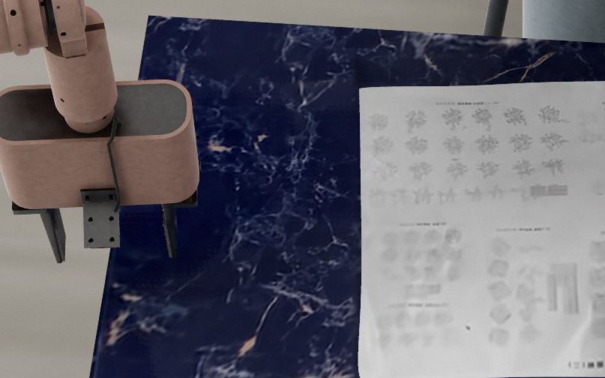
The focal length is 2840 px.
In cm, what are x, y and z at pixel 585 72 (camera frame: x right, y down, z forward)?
(24.4, -10.0, 245.2)

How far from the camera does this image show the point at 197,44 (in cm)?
249.3

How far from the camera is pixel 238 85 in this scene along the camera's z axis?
246.7 centimetres

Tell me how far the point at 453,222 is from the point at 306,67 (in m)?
0.205

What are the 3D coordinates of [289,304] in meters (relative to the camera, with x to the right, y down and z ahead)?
(-0.011, 0.095, 2.350)

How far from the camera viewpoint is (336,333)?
2332 mm

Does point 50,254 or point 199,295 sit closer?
point 199,295

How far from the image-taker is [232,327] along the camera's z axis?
234.2 centimetres

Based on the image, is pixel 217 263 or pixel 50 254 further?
pixel 50 254

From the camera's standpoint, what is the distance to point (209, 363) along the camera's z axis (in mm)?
2325

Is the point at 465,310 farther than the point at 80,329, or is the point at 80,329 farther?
the point at 80,329

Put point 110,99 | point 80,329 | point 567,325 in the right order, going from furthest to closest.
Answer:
point 80,329
point 567,325
point 110,99

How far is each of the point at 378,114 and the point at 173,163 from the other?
0.360 m

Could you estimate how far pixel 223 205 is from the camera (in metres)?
2.404

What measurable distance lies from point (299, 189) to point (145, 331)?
18.4 centimetres

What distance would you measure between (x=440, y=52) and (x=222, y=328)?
326mm

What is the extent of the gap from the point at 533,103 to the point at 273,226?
25.0 centimetres

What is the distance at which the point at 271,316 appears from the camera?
234.5 cm

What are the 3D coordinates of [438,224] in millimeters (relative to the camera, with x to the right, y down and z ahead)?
(114, 30, 2378)

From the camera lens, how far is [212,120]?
245.0 centimetres

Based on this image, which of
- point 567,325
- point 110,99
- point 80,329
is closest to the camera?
point 110,99

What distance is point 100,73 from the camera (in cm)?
203.6

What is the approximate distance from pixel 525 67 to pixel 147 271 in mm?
376
